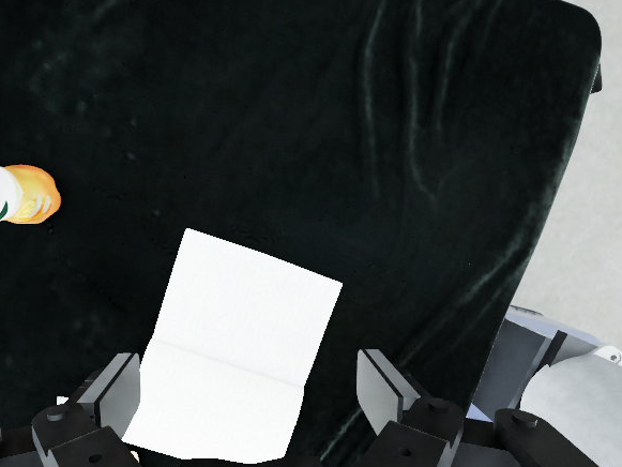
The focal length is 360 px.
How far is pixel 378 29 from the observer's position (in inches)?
18.01

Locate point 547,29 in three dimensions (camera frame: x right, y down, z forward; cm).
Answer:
(26.8, -23.8, 49.8)

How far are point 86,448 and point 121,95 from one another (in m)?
0.438

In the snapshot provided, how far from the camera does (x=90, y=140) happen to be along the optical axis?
39.8 centimetres

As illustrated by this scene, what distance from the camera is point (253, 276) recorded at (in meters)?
0.449

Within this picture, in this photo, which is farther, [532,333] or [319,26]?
[532,333]

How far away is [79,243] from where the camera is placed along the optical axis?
40.4 cm

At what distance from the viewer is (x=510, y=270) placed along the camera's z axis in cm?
51.7

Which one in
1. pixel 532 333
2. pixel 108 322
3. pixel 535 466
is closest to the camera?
pixel 535 466

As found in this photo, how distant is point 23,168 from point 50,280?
0.142 meters

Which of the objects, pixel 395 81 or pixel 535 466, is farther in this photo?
pixel 395 81

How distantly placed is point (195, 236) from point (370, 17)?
1.093 feet

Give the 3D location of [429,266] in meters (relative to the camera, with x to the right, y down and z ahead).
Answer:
(0.142, 0.047, 0.496)

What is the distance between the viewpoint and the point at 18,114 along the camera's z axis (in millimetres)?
379

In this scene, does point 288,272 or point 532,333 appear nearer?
point 288,272

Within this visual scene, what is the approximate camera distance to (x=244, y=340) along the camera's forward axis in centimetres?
45.2

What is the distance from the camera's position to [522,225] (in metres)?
0.515

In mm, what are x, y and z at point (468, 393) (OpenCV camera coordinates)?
(203, 223, 522)

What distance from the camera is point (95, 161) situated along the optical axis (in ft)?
1.316

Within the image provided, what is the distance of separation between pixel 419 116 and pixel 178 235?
0.331m

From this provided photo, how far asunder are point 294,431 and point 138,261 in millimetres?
312

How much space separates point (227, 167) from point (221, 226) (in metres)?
0.073

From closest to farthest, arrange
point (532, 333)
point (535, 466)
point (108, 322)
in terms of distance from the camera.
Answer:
point (535, 466)
point (108, 322)
point (532, 333)
